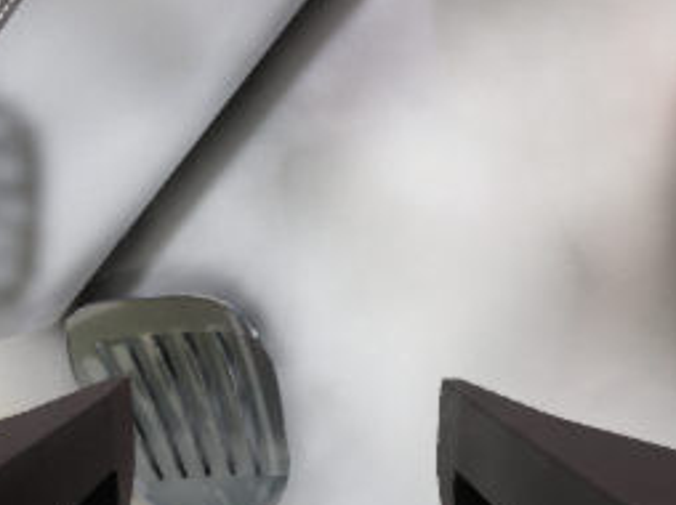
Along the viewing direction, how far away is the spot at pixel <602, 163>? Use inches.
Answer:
18.1 inches
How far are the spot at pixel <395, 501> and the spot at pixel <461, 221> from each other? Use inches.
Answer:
4.8 inches
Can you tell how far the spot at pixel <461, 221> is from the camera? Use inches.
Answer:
18.6 inches
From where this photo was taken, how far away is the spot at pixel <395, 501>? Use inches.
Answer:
19.0 inches
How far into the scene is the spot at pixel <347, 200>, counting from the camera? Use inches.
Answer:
18.9 inches
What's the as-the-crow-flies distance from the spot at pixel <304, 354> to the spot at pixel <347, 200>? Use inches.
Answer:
2.7 inches
